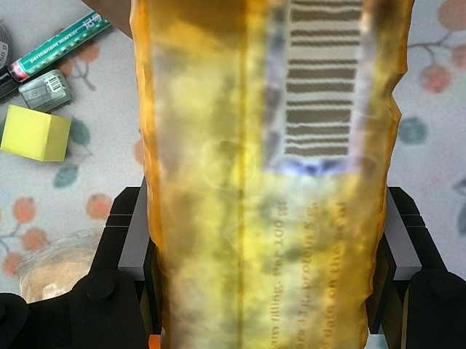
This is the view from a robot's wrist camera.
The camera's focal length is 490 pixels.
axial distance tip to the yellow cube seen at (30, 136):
20.7 centimeters
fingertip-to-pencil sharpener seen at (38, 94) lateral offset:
Left by 16.0 centimeters
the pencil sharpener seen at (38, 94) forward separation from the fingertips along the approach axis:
24.4 centimeters
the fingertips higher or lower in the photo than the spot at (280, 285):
Higher
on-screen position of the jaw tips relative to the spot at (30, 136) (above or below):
Below
